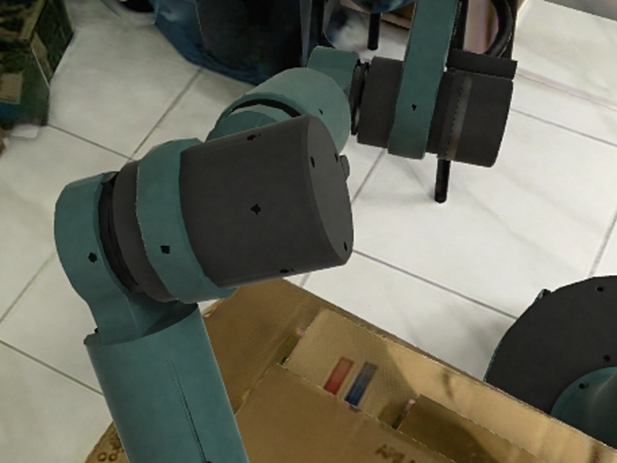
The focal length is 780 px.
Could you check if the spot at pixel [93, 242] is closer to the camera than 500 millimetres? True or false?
true
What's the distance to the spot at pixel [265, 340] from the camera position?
656 millimetres
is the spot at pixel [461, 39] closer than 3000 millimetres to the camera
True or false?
true
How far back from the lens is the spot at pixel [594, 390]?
1076 millimetres
